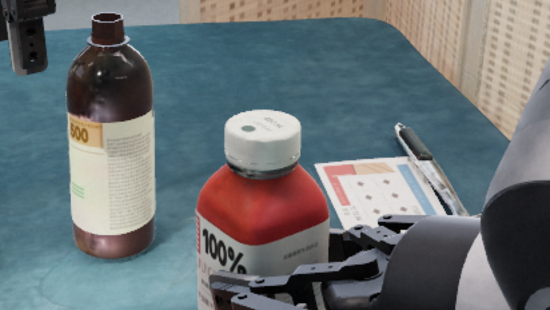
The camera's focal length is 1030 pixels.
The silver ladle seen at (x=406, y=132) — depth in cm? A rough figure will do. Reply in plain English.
Around 101cm.
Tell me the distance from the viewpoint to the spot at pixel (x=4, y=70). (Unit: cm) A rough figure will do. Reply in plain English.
118cm, roughly.
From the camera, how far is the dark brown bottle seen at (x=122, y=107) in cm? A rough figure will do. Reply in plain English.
Close to 75cm.
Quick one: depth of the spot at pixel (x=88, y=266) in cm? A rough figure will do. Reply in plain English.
The depth is 80cm.
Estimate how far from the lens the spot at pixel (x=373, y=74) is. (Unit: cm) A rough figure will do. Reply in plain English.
About 119cm from the camera.
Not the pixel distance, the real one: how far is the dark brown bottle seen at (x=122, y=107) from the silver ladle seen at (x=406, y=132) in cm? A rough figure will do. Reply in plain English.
~35cm
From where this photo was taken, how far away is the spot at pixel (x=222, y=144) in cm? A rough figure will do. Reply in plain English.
It's about 101cm away.
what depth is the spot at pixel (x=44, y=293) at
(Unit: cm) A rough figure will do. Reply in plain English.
Looks like 77cm.
